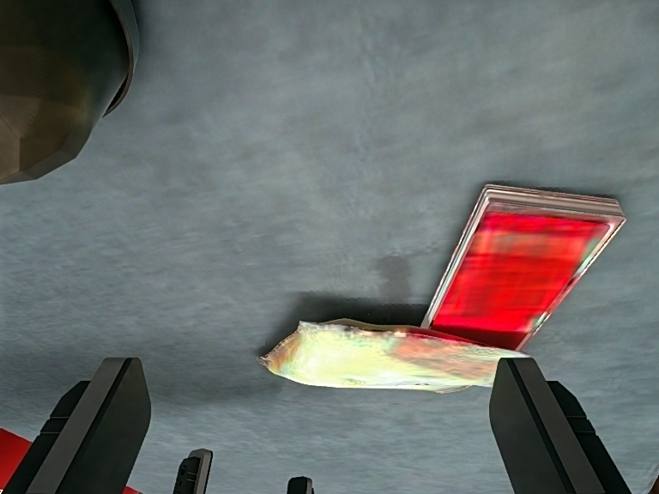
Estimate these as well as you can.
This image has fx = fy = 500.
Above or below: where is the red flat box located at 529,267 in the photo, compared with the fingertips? Above.
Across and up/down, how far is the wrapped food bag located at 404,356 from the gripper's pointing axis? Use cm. Right 5 cm, down 14 cm.
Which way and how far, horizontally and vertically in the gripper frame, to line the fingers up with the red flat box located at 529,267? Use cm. Right 12 cm, down 6 cm.
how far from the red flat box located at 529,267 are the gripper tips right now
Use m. Approx. 0.20 m.
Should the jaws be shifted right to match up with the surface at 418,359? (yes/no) Yes.
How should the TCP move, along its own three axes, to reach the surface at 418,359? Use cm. Right 6 cm, down 14 cm, forward 16 cm.
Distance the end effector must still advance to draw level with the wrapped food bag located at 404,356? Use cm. Approx. 16 cm.
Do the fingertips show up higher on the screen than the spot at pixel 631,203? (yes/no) No.
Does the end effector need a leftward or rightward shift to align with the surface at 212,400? Left.
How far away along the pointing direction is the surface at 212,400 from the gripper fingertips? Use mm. Approx. 249 mm.
